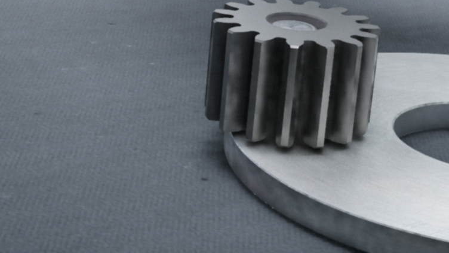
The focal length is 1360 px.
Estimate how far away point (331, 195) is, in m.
0.305
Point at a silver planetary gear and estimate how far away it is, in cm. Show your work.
Pixel: (240, 91)
Opposite edges: (207, 64), (374, 82)
Span in pixels = √((374 - 207)² + (82 - 64)²) = 168 px
Real span ≈ 4.1 cm
Depth = focal length · real span / span in pixels = 1360 · 4.1 / 168 = 33.2 cm
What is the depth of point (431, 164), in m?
0.329
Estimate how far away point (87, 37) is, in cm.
42.4
